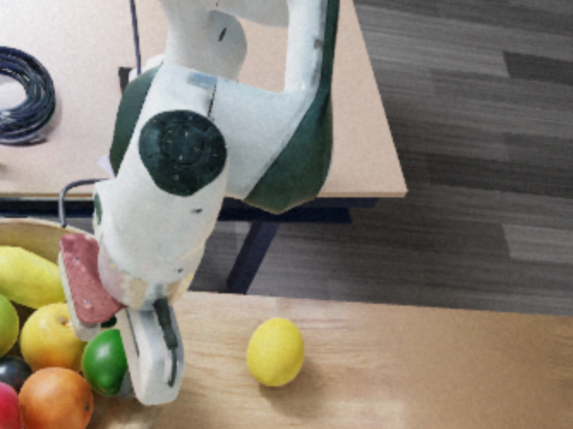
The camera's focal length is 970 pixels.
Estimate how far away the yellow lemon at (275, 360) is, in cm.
117.0
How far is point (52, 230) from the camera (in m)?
1.07
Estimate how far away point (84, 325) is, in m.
0.84
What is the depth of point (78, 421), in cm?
98.6
